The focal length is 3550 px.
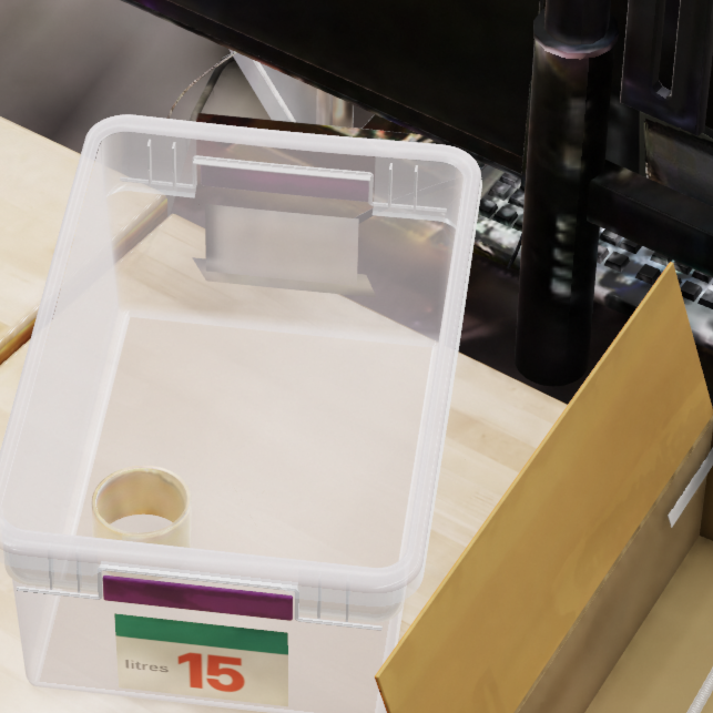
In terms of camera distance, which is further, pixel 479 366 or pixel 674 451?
pixel 479 366

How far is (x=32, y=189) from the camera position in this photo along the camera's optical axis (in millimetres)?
2606

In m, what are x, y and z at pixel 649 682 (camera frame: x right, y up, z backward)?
(0.187, -0.208, -2.268)

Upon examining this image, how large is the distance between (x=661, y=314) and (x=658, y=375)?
3.8 centimetres

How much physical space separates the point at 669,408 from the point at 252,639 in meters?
0.300

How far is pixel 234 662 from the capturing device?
220.9 centimetres

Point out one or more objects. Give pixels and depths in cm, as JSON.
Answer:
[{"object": "clear plastic bin", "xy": [309, 459], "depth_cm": 241.2}]

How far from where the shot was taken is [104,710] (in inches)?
88.55

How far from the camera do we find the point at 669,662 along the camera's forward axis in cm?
228.1

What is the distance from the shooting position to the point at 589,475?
2.153 metres

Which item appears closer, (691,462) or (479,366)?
(691,462)

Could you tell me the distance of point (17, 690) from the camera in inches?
88.96

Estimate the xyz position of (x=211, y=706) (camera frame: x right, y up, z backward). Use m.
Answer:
(-0.092, -0.222, -2.253)

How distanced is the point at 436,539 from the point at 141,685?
0.241 meters

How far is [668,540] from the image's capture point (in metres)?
2.289

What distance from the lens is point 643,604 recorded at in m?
2.290

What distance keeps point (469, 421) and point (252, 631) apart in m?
0.319
